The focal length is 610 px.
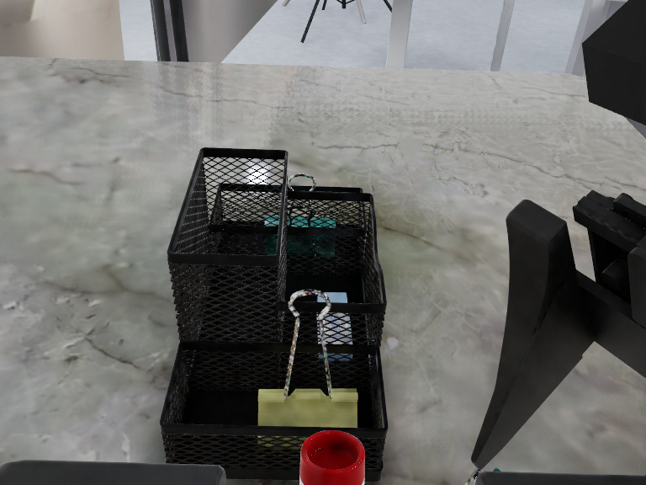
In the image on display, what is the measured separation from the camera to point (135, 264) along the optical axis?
0.422 m

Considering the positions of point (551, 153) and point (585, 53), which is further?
point (551, 153)

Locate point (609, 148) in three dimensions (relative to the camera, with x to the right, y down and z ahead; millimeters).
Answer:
(277, -91, 592)

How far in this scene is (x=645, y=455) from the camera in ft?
1.036

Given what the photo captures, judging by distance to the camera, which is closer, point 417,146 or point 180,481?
point 180,481

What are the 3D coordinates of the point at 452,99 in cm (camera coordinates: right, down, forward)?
(14.3, -15.6, 67.1)

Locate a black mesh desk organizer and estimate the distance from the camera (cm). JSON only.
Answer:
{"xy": [250, 310], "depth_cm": 38.6}

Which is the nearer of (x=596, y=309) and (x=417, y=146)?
(x=596, y=309)

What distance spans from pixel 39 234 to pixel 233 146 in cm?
19.0

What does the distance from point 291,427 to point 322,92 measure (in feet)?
1.547

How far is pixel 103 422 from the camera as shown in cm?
31.8

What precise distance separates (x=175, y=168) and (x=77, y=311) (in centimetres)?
18.2

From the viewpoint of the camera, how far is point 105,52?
1006 millimetres

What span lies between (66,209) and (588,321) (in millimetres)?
380

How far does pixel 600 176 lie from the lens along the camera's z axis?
0.548 meters

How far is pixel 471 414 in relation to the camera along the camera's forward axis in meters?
0.332

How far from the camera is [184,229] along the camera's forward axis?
1.035 feet

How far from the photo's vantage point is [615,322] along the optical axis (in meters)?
0.246
